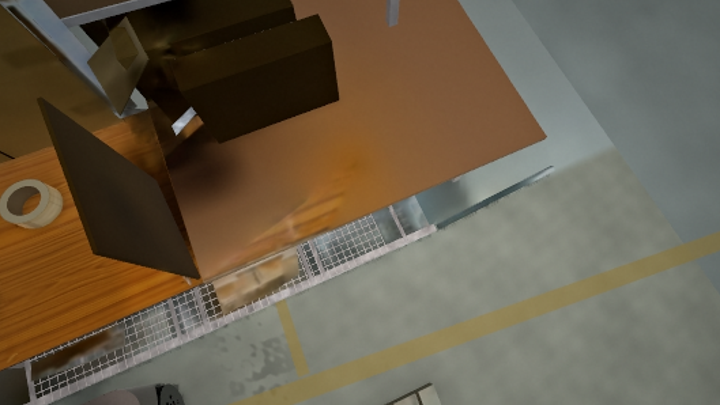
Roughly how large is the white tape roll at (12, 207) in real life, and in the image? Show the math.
Physical span ≈ 11.2 cm
Edges: (20, 225), (41, 182)
Apparent span = √((41 − 20)² + (225 − 182)²) = 48 px
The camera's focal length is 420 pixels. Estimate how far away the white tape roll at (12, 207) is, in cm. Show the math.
Distance = focal length × physical span / apparent span = 420 × 11.2 / 48 = 98.0 cm
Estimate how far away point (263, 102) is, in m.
1.062
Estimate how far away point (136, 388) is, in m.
1.379
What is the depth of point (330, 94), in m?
1.158
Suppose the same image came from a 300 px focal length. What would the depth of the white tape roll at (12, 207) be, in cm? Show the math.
Distance = focal length × physical span / apparent span = 300 × 11.2 / 48 = 70.0 cm
